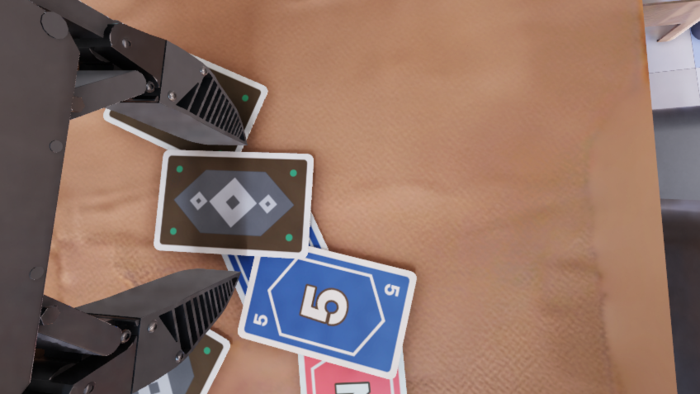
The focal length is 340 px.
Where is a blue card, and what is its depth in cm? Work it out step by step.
Location: (310, 315)
Edge pixels: (247, 287), (406, 326)
Apparent size = √((406 − 247)² + (326 − 287)²) = 164 px
Real size ≈ 8.3 cm
Depth = focal length × real size / apparent size = 340 × 8.3 / 164 = 17.2 cm
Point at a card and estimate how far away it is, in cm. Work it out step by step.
Location: (267, 218)
Edge pixels: (158, 197), (311, 206)
Apparent size = √((311 − 158)² + (206 − 197)²) = 153 px
Real size ≈ 8.4 cm
Depth = focal length × real size / apparent size = 340 × 8.4 / 153 = 18.7 cm
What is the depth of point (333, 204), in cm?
17.7
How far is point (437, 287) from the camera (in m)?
0.169
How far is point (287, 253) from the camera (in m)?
0.170
